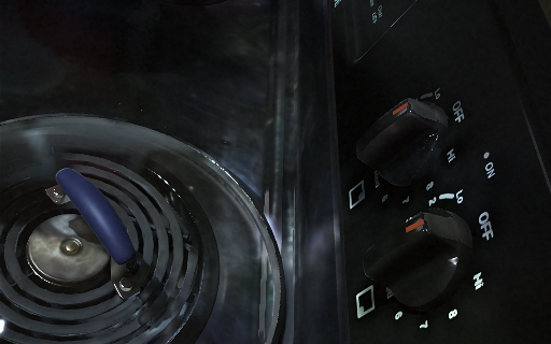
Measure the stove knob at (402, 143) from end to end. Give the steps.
Physical span ≈ 4.9 cm
Edge pixels: (379, 173), (433, 104)
Span in the image = sqrt((433 - 379)^2 + (173 - 104)^2) = 88 px
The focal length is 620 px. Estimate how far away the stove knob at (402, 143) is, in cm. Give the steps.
Depth = focal length * physical span / span in the image = 620 * 4.9 / 88 = 34.5 cm
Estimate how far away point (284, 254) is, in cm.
53.6
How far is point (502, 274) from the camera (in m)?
0.259
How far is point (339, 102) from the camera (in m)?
0.445
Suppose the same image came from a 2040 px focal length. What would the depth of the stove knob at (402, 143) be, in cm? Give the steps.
Depth = focal length * physical span / span in the image = 2040 * 4.9 / 88 = 113.6 cm
